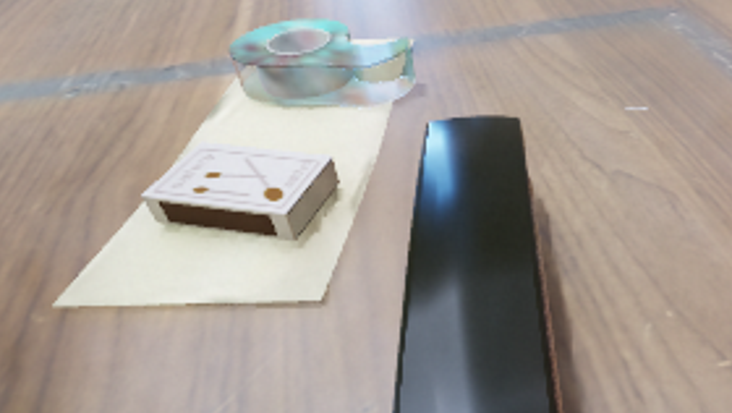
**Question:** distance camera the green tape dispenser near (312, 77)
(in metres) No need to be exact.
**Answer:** 0.29 m from the camera.

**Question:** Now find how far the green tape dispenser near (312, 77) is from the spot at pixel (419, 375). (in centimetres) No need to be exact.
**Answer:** My estimate is 20 cm.

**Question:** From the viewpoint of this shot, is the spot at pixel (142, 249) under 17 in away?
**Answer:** Yes.

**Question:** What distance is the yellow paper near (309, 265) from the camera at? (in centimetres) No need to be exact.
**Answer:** I'd estimate 21 cm.

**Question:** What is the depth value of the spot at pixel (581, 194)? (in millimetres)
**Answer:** The camera is 217 mm from the spot at pixel (581, 194).

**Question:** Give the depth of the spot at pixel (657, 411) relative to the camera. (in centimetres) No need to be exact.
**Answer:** 14 cm from the camera.

